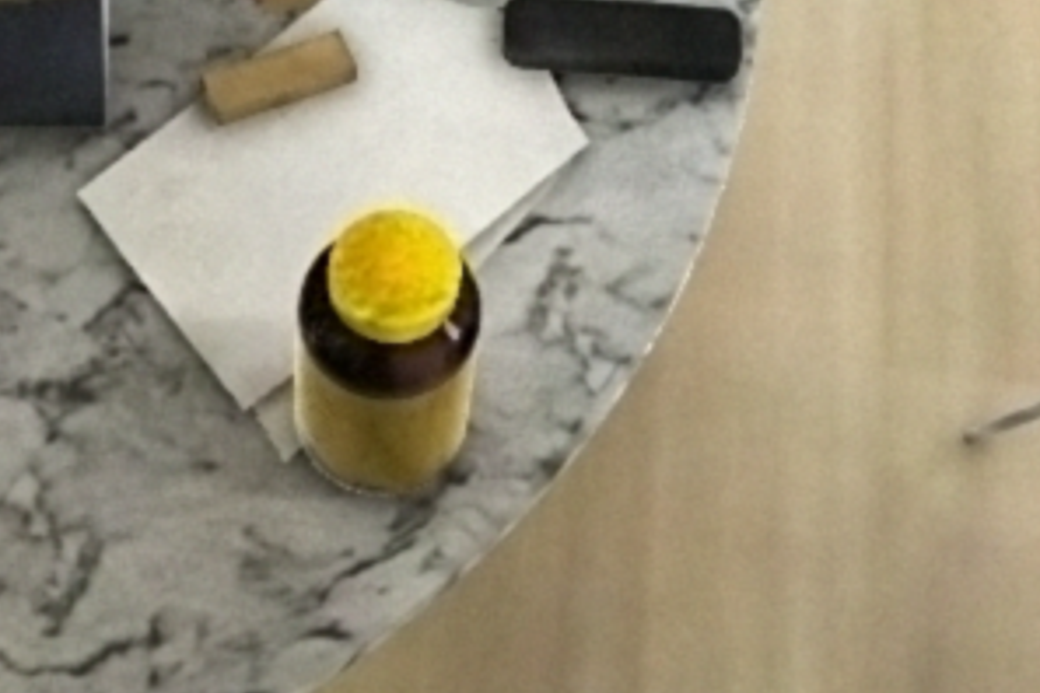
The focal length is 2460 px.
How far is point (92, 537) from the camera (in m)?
1.13
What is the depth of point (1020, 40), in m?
2.22
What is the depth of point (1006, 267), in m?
2.11
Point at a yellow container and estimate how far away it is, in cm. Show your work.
Location: (355, 404)
Endpoints: (294, 361), (472, 381)
Size in the image = sqrt((472 - 294)^2 + (381 - 361)^2) = 179 px
Actual size: about 7.8 cm
Depth = focal length * actual size / size in the image = 2460 * 7.8 / 179 = 107.2 cm
